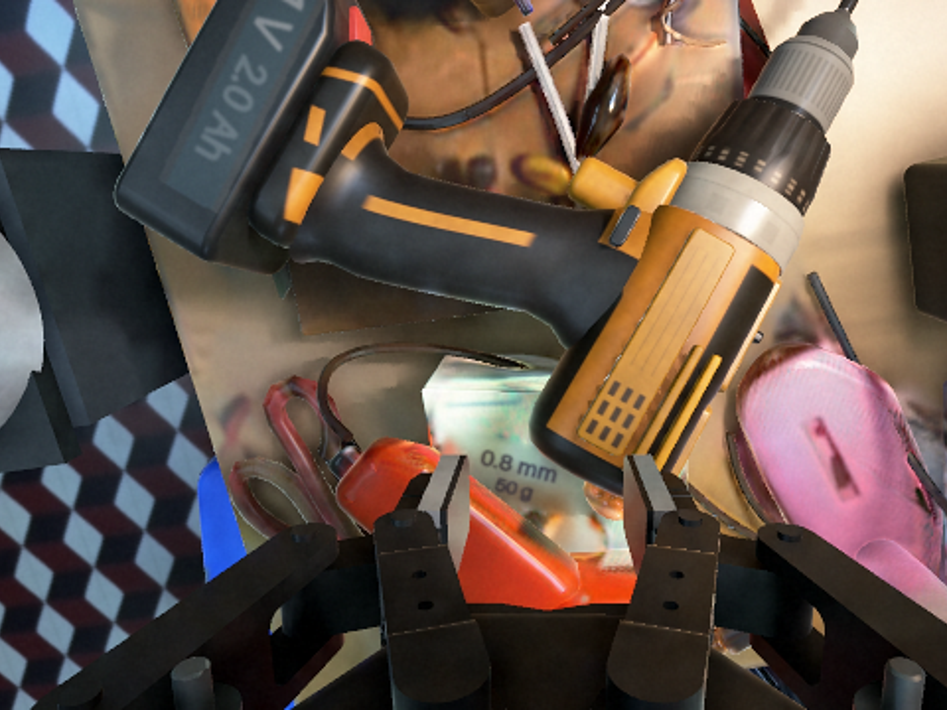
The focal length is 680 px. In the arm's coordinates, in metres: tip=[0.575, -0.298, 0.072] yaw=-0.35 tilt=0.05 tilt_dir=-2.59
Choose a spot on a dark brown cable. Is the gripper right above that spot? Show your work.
Dark brown cable: pixel (407, 346)
Going straight down, the gripper lands at: (550, 426)
Gap right in the image ≈ -0.067 m
Gap up in the image ≈ 0.008 m
Image right, in the arm's axes = (cos(yaw), sin(yaw)) = (cos(-0.35), sin(-0.35)) = (0.939, -0.343)
Image up, in the arm's axes = (-sin(yaw), cos(yaw)) = (0.343, 0.939)
Move = gap right × image right + gap up × image up = -0.067 × (0.939, -0.343) + 0.008 × (0.343, 0.939) = (-0.060, 0.030) m
Target = tip + move = (0.575, -0.298) + (-0.060, 0.030) = (0.515, -0.268) m
Length of the move = √((-0.060)² + 0.030²) = 0.067 m
Lined up (within 0.02 m)? 0.067 ≥ 0.02, so no
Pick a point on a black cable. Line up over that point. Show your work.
Black cable: pixel (448, 123)
Going straight down, the gripper lands at: (550, 426)
Gap right in the image ≈ -0.044 m
Gap up in the image ≈ 0.102 m
Image right, in the arm's axes = (cos(yaw), sin(yaw)) = (cos(-0.35), sin(-0.35)) = (0.939, -0.343)
Image up, in the arm's axes = (-sin(yaw), cos(yaw)) = (0.343, 0.939)
Move = gap right × image right + gap up × image up = -0.044 × (0.939, -0.343) + 0.102 × (0.343, 0.939) = (-0.006, 0.111) m
Target = tip + move = (0.575, -0.298) + (-0.006, 0.111) = (0.569, -0.187) m
Length of the move = √((-0.006)² + 0.111²) = 0.111 m
Already lined up (within 0.02 m)? 0.111 ≥ 0.02, so no
